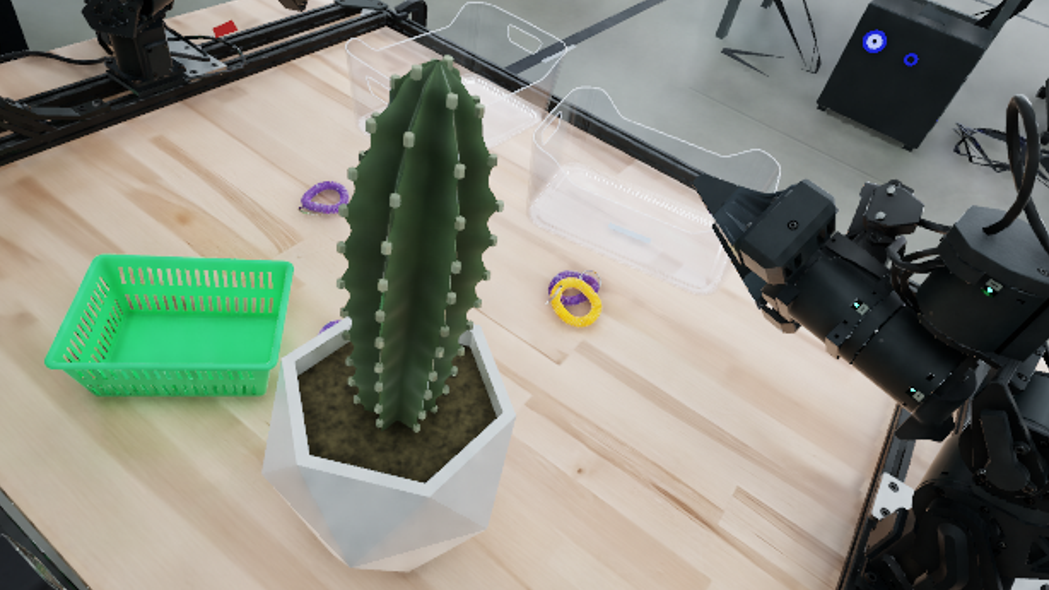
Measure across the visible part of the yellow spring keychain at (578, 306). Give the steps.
True size ≈ 5.4 cm
Edges: (556, 284), (594, 322)
Size in the image = sqrt((594 - 556)^2 + (322 - 284)^2) = 54 px
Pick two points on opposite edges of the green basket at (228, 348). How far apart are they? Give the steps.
True size ≈ 11.5 cm
Edges: (166, 396), (171, 256)
Size in the image = sqrt((171 - 166)^2 + (396 - 256)^2) = 140 px
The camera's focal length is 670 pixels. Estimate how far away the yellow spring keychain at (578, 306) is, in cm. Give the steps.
Depth = focal length * true size / size in the image = 670 * 5.4 / 54 = 67.0 cm
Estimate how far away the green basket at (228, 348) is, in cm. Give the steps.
Depth = focal length * true size / size in the image = 670 * 11.5 / 140 = 55.0 cm
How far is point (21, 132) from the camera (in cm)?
68.1
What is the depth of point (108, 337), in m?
0.548
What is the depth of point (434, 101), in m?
0.241
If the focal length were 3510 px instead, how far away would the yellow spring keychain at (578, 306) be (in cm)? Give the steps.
Depth = focal length * true size / size in the image = 3510 * 5.4 / 54 = 351.0 cm
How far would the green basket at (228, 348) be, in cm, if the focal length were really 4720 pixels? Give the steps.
Depth = focal length * true size / size in the image = 4720 * 11.5 / 140 = 387.7 cm
